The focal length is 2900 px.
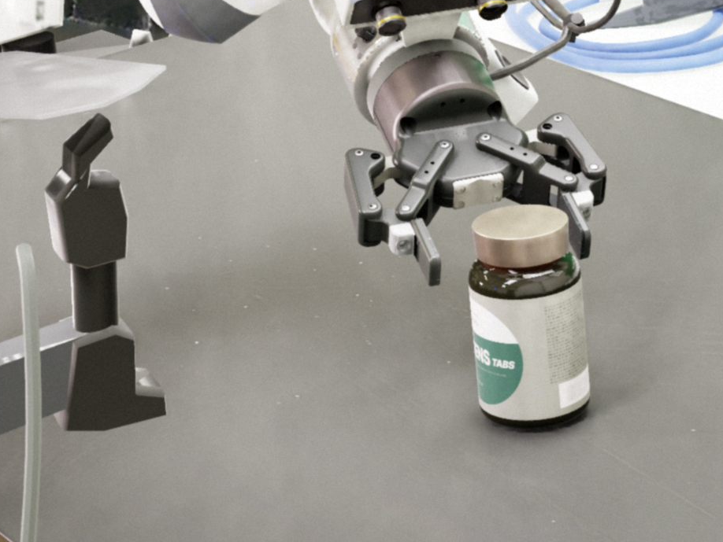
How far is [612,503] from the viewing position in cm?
153.9

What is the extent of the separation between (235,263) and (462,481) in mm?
388

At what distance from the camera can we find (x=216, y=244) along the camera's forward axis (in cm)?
196.1

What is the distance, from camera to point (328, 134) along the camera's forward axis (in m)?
2.153

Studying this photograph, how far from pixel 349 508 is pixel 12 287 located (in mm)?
440

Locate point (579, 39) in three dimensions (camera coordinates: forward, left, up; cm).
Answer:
(236.9, -17.8, 18.9)

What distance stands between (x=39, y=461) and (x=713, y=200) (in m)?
0.998

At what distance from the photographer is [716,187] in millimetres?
1969

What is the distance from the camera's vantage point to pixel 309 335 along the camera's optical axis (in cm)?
179.6

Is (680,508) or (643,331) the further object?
(643,331)

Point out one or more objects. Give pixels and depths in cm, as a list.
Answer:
- translucent flat sheet (5, 86): 231.6 cm
- supplement bottle (550, 360): 161.6 cm
- blue cable coil (638, 53): 232.1 cm

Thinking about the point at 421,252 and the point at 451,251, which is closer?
the point at 421,252

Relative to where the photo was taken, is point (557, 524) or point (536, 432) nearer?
point (557, 524)

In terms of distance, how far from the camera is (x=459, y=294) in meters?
1.835

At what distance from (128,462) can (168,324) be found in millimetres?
203

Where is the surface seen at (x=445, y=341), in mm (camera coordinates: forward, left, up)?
(1767, -51, -43)

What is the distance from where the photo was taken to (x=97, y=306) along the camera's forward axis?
1117mm

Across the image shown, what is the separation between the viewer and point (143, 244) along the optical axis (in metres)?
1.975
